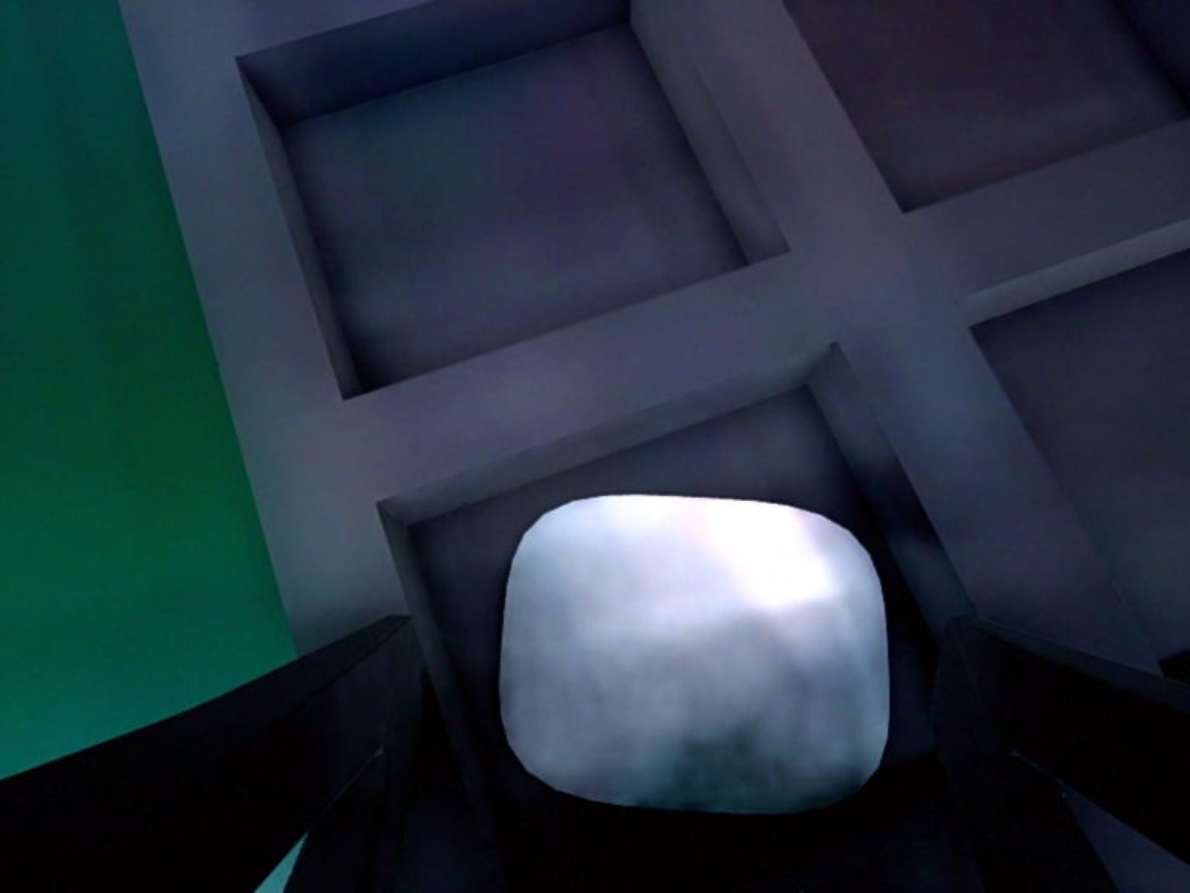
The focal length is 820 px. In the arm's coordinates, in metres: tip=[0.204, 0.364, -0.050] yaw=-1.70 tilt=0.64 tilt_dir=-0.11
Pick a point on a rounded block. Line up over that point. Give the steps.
Rounded block: at (629, 617)
Spot straight below the gripper: (666, 668)
Gap right in the picture ≈ -0.005 m
Gap up in the picture ≈ 0.006 m
Picture right, in the arm's axes = (cos(yaw), sin(yaw)) = (cos(-1.70), sin(-1.70)) = (-0.129, -0.992)
Picture up, in the arm's axes = (-sin(yaw), cos(yaw)) = (0.992, -0.129)
Move = gap right * picture right + gap up * picture up = -0.005 * (-0.129, -0.992) + 0.006 * (0.992, -0.129) = (0.007, 0.004) m
Target = tip + move = (0.204, 0.364) + (0.007, 0.004) = (0.211, 0.368) m
Length of the move = sqrt(0.007^2 + 0.004^2) = 0.008 m
Already lined up (within 0.02 m)? 0.008 < 0.02, so yes
